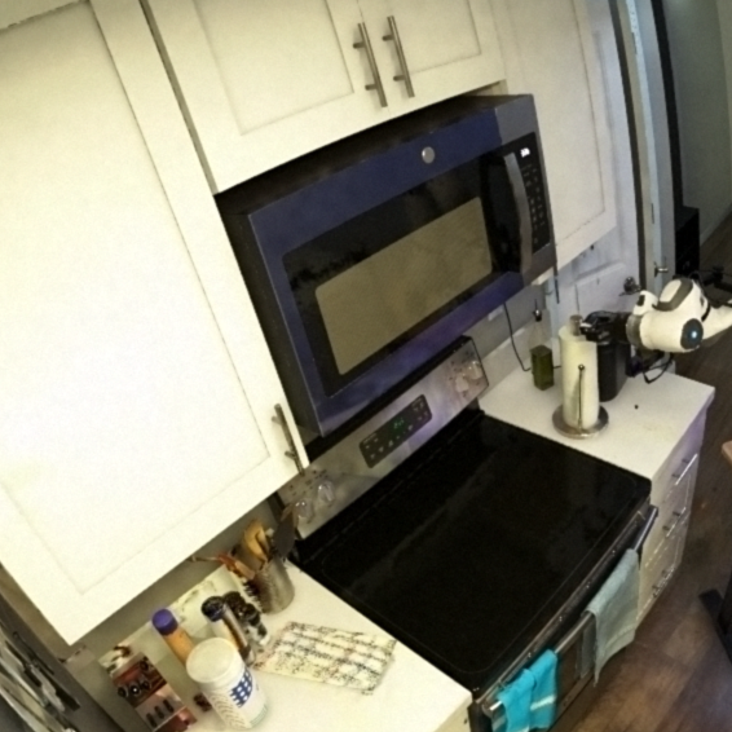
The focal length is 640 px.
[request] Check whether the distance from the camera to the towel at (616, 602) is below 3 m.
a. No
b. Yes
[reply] b.
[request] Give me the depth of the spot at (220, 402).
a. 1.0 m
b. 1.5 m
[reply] a.
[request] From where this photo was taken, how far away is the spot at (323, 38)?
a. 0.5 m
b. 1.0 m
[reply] b.
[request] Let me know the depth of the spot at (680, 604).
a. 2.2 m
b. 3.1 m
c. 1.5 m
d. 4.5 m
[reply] a.
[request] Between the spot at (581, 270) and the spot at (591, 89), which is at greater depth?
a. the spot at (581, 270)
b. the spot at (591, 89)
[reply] a.
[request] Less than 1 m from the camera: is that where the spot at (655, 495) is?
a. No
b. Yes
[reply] a.
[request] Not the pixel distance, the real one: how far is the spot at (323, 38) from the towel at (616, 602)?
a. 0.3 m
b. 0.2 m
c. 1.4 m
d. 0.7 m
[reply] c.
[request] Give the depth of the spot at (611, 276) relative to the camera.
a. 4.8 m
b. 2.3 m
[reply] b.
